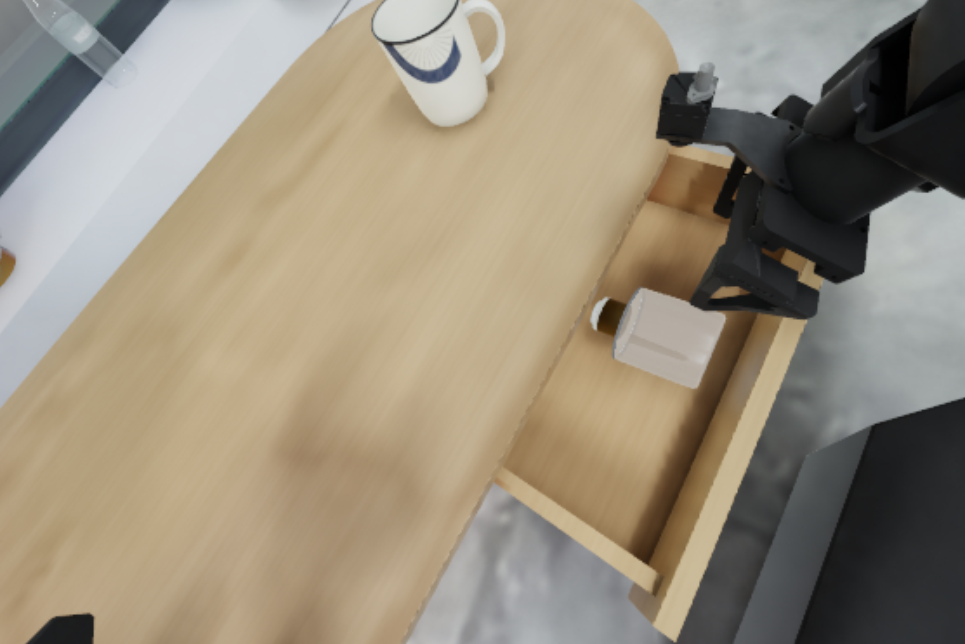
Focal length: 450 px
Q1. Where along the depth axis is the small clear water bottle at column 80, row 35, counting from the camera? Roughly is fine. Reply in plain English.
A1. From the viewpoint of this photo, the small clear water bottle at column 80, row 35 is 0.74 m away.

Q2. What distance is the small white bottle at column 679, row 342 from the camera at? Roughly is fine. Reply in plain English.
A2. The depth of the small white bottle at column 679, row 342 is 0.35 m.

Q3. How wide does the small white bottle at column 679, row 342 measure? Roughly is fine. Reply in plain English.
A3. To fit around the small white bottle at column 679, row 342, the fingers should spread 0.06 m.

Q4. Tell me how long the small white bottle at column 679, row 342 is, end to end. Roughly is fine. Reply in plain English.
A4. Tip to tip, the small white bottle at column 679, row 342 measures about 0.10 m.

